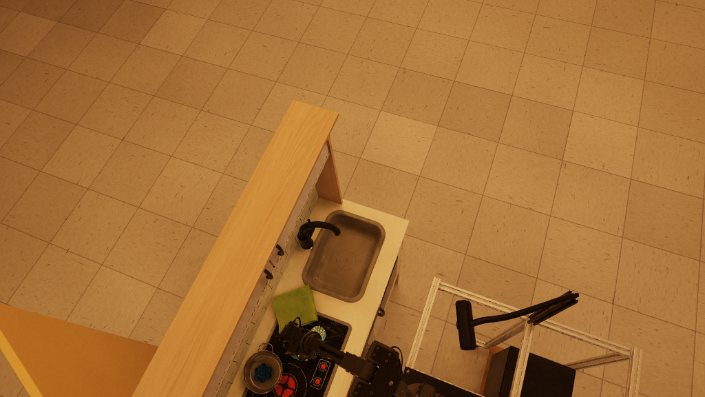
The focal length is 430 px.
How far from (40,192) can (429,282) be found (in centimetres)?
195.9

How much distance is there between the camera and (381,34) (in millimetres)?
2485

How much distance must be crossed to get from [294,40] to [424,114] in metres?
0.903

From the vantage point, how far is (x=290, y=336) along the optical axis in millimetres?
922

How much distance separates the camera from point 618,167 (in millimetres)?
2026

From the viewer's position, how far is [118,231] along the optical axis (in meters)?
2.049

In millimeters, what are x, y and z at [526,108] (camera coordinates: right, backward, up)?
(883, -2202, 456)

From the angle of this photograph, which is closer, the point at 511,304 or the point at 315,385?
the point at 315,385

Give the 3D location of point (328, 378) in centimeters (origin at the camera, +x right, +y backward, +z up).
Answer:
(-5.9, -107.4, -44.6)

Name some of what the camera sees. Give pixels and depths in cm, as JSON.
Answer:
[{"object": "silver metal pot", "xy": [274, 360], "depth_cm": 109.9}]

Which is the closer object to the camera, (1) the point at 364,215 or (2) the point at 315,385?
(2) the point at 315,385

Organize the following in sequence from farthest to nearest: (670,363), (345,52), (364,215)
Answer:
(345,52)
(670,363)
(364,215)

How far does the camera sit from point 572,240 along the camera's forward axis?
6.195 ft

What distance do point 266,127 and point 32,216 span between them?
47.61 inches

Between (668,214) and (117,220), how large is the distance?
8.291 ft

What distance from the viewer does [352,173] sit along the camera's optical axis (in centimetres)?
210.4

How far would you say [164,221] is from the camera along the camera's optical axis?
6.744 ft

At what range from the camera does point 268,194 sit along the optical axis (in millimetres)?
823
